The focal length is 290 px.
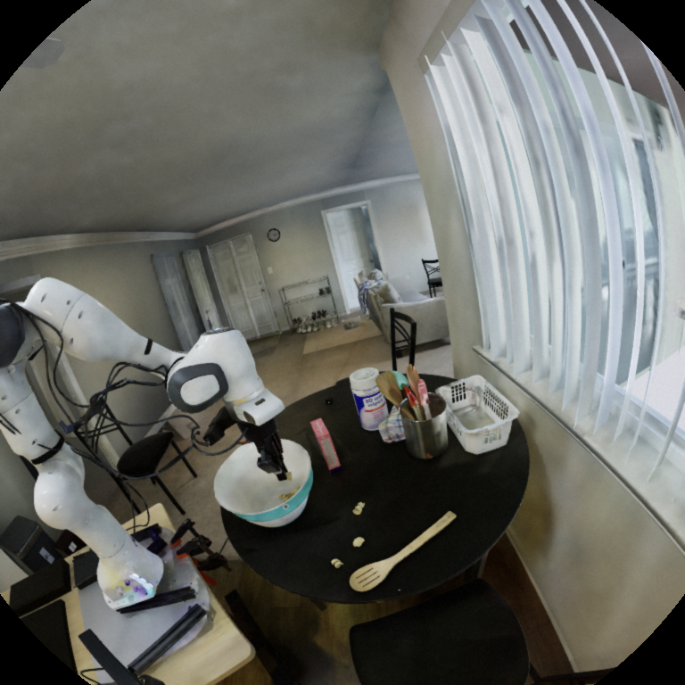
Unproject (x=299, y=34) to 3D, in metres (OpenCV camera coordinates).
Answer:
(-0.190, -1.357, 0.764)

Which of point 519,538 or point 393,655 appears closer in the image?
point 393,655

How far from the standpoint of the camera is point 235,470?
31.06 inches

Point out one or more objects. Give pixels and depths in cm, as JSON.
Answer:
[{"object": "wooden spatula", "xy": [387, 564], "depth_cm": 51.6}, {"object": "brown wooden utensil", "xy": [392, 392], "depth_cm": 87.5}, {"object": "white plastic basket", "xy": [472, 433], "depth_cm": 73.9}]

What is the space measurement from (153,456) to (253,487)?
1360 millimetres

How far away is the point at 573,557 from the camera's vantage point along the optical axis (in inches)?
21.05

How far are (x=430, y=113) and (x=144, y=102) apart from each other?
1347 mm

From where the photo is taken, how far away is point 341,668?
650 mm

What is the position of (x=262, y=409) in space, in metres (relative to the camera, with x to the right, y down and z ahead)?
(-0.141, 0.119, 0.494)

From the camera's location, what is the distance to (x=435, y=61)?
2.064 feet

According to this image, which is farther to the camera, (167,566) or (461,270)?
(461,270)

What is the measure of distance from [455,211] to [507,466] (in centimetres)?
92.8

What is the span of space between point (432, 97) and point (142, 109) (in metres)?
1.385

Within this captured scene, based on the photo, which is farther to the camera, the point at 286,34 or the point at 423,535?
the point at 286,34

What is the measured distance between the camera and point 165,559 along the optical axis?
56.3cm

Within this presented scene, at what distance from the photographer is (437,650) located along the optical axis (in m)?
0.427

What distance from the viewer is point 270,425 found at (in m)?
0.554

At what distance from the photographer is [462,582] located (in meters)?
0.923
